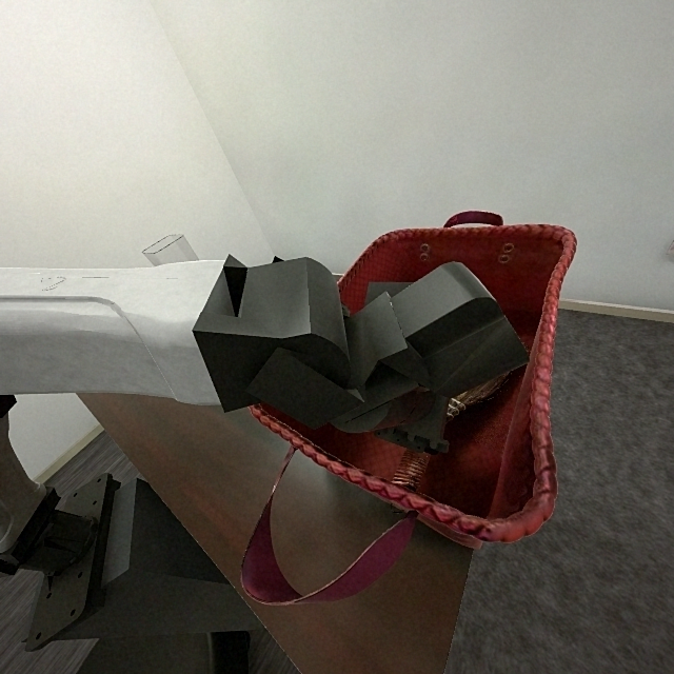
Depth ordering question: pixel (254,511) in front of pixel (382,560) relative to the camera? Nope
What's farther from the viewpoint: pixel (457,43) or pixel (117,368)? pixel (457,43)
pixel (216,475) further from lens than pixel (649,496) Nope
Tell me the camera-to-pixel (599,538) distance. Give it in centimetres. 75.4
